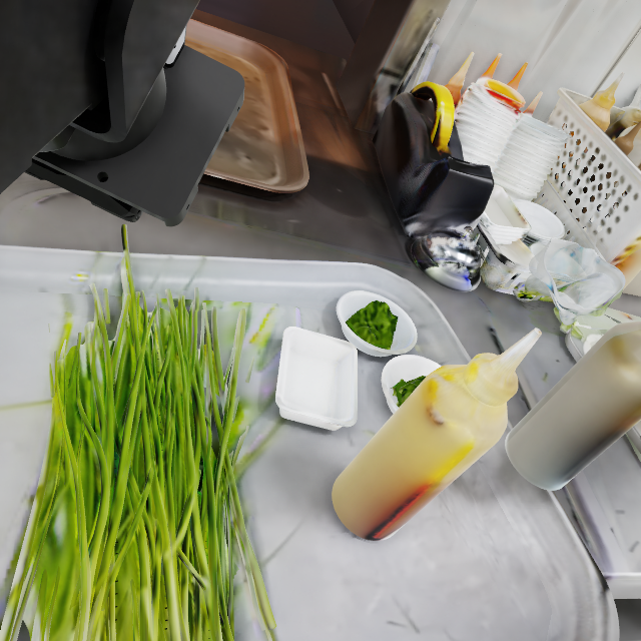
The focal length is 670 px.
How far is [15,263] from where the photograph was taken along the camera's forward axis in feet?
1.515

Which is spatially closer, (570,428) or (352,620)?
(352,620)

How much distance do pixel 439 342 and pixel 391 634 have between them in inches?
10.36

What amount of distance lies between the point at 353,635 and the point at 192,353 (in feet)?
0.696

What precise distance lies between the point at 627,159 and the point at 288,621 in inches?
24.84

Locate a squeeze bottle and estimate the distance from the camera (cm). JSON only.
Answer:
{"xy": [567, 431], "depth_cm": 42.4}

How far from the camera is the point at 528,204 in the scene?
2.760 ft

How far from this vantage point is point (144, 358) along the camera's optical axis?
1.491 feet

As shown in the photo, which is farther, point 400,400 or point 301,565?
point 400,400

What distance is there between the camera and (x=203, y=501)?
38.8 cm

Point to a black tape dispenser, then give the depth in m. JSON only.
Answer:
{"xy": [429, 180], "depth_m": 0.703}

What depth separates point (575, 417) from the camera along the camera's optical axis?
41.8 cm

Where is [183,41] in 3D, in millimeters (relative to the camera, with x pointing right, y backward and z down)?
(-52, -254, -106)

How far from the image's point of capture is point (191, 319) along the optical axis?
0.498 metres

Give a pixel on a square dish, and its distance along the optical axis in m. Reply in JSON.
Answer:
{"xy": [324, 385], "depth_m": 0.509}

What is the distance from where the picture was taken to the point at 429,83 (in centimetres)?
75.8

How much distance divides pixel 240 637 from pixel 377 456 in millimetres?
123

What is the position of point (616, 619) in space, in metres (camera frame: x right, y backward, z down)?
(0.193, -0.435, 0.195)

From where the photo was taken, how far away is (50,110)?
160 millimetres

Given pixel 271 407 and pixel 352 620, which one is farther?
pixel 271 407
